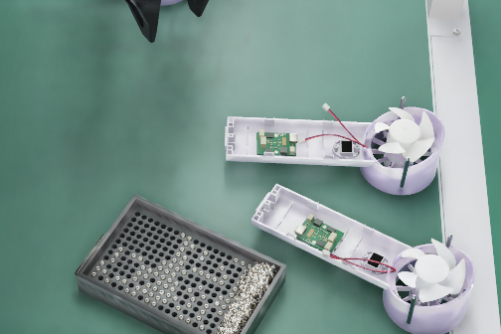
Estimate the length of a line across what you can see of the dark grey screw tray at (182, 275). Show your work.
Physical span ≈ 14.1 cm
Opposite edges: (100, 236), (263, 318)
Span in pixels = sqrt((263 - 100)^2 + (318 - 236)^2) = 182 px
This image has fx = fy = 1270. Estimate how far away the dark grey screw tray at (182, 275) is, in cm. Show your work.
Depth = focal length * physical span / span in pixels = 1270 * 14.1 / 182 = 98.4 cm
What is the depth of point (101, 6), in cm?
116.1
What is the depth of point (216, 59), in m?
1.124
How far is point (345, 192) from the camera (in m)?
1.038
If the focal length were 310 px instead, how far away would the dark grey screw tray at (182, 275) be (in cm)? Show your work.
Depth = focal length * physical span / span in pixels = 310 * 14.1 / 182 = 24.0 cm
